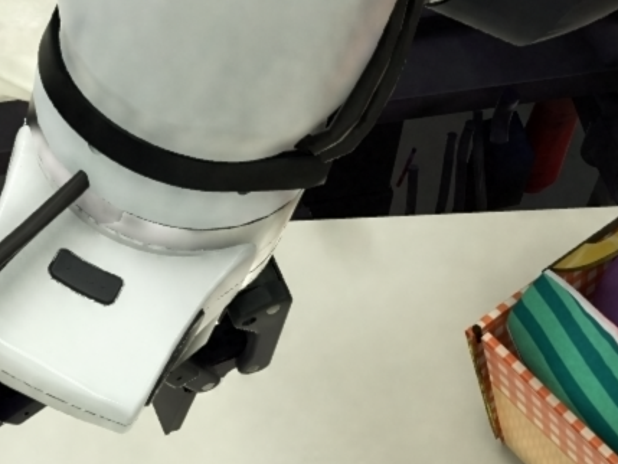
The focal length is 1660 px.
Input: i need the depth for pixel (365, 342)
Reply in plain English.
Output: About 86.1 centimeters from the camera.
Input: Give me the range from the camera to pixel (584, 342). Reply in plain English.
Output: 73.3 centimeters, roughly.
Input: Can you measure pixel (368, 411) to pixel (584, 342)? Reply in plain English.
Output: It comes to 14.4 centimeters.
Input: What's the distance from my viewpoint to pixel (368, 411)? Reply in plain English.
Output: 83.7 centimeters, roughly.
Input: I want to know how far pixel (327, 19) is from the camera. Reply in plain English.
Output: That's 40.7 centimeters.
